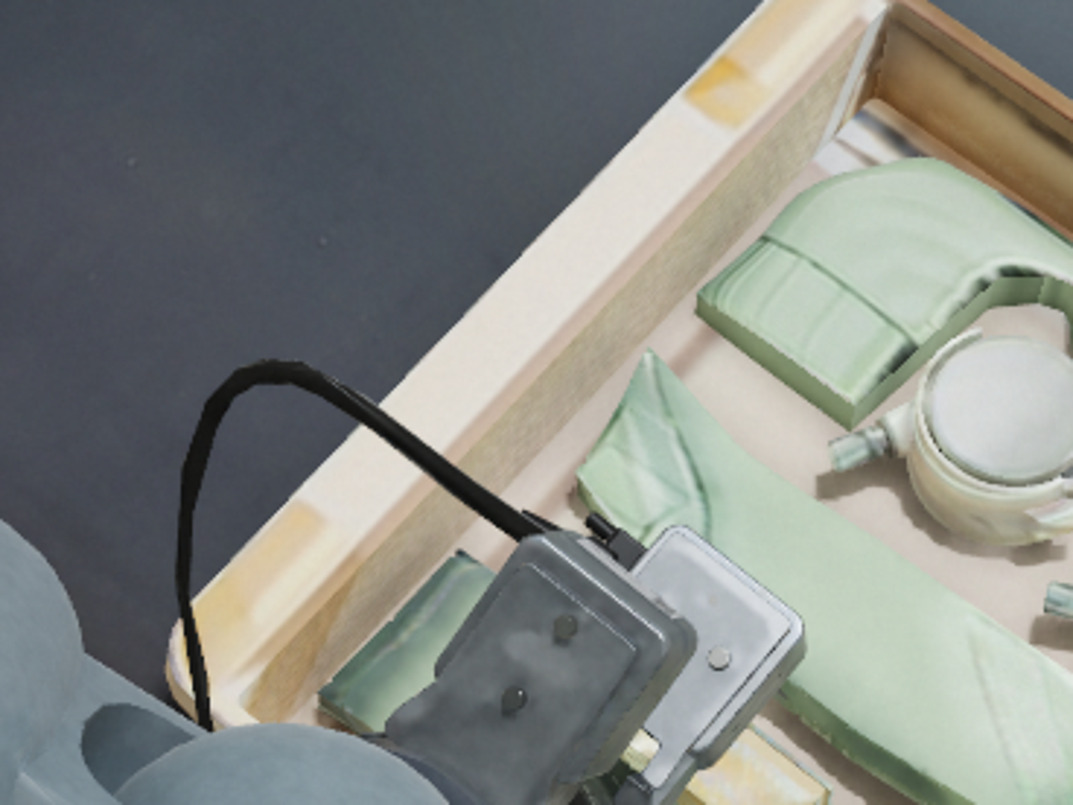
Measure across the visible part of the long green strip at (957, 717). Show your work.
Actual size ≈ 5.1 cm
Edge pixels: (901, 791), (1020, 636)
Size in the image = √((1020 − 901)² + (791 − 636)²) = 195 px
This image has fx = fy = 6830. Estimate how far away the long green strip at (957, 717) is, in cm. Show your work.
Depth = focal length × actual size / size in the image = 6830 × 5.1 / 195 = 178.6 cm
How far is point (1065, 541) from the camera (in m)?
1.806
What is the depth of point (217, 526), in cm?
181.2
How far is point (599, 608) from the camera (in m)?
1.482
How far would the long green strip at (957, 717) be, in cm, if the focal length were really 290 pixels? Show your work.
Depth = focal length × actual size / size in the image = 290 × 5.1 / 195 = 7.6 cm
